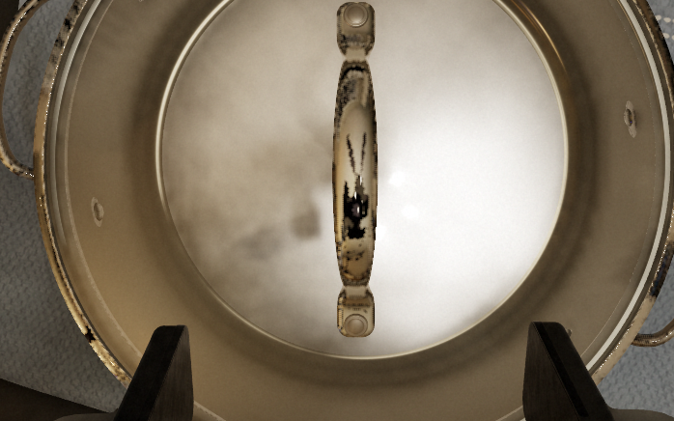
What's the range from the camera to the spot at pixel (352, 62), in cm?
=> Roughly 25.6 cm.
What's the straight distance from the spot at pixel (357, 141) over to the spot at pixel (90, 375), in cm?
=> Roughly 26.3 cm.
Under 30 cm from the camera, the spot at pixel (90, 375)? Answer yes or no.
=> No.
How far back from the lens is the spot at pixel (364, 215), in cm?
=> Roughly 24.6 cm.
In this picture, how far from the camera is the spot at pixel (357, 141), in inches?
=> Roughly 9.6 in.
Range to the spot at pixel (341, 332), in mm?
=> Roughly 288 mm.
